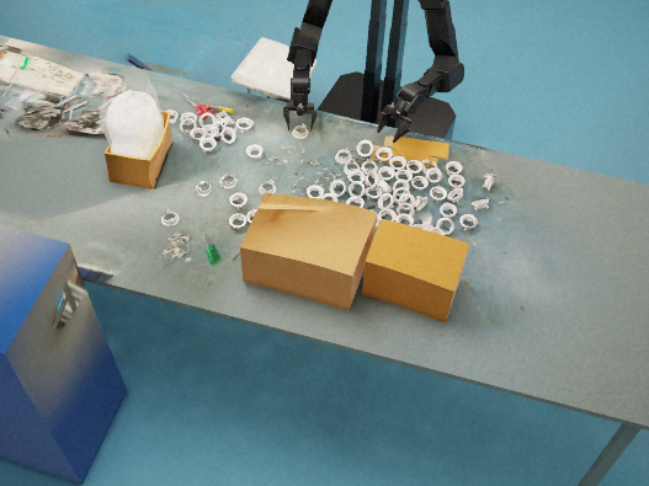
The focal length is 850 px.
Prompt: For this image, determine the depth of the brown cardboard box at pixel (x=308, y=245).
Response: The depth at the brown cardboard box at pixel (x=308, y=245) is 2.68 meters.

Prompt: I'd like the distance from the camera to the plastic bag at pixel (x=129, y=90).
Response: The plastic bag at pixel (x=129, y=90) lies at roughly 2.99 meters from the camera.

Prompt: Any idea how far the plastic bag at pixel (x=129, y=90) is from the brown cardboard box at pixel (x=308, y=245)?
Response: The plastic bag at pixel (x=129, y=90) and the brown cardboard box at pixel (x=308, y=245) are 0.89 meters apart.

